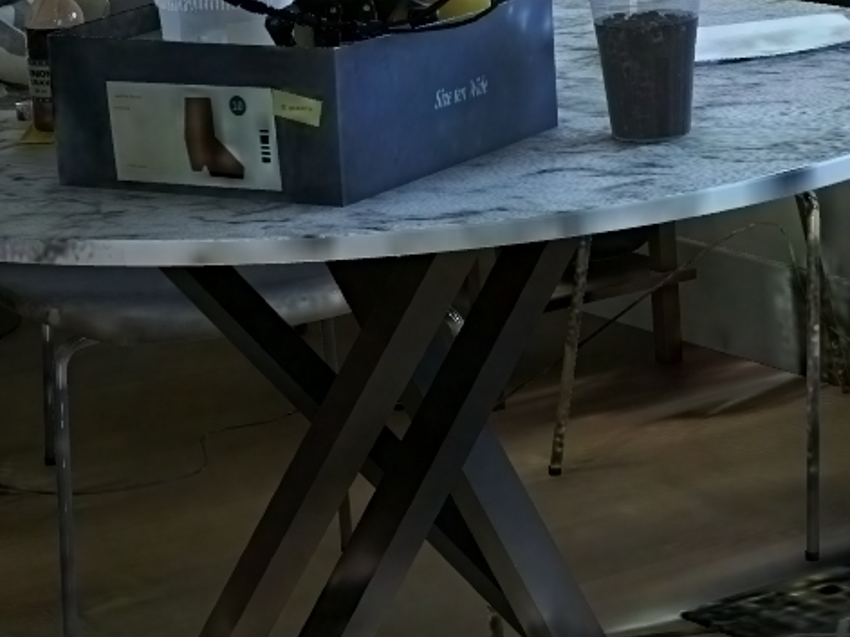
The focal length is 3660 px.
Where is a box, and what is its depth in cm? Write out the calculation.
Pixel: (399, 114)
Edges: (52, 118), (555, 83)
Size in the image = √((555 − 52)² + (118 − 83)²) = 504 px
Physical size ≈ 39.3 cm
Depth = focal length × physical size ÷ size in the image = 3660 × 39.3 ÷ 504 = 285.4 cm
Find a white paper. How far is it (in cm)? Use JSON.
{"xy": [742, 49], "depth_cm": 315.4}
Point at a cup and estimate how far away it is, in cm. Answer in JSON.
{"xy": [637, 92], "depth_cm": 280.4}
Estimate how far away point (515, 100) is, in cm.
283.2
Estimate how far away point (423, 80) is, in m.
2.716
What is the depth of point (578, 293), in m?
4.513
